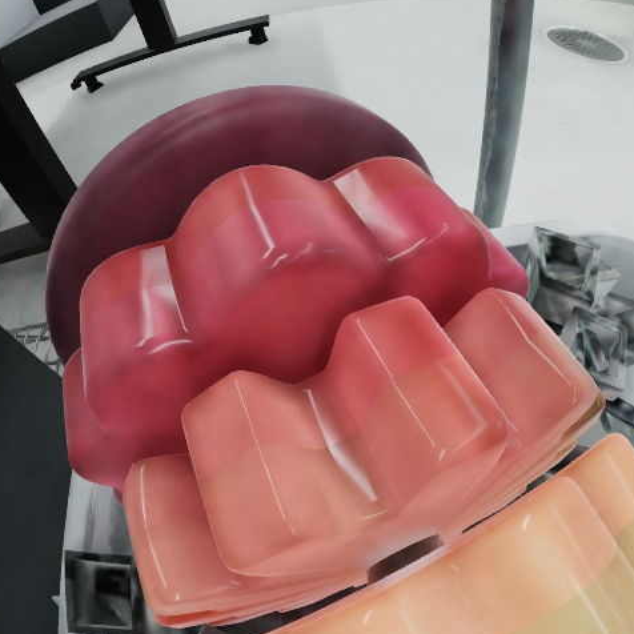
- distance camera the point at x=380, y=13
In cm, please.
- 107.4 cm
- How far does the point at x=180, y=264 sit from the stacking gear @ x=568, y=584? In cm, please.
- 8.5 cm
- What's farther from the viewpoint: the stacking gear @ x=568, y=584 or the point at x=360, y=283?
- the point at x=360, y=283
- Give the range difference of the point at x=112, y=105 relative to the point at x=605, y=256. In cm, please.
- 78.6 cm
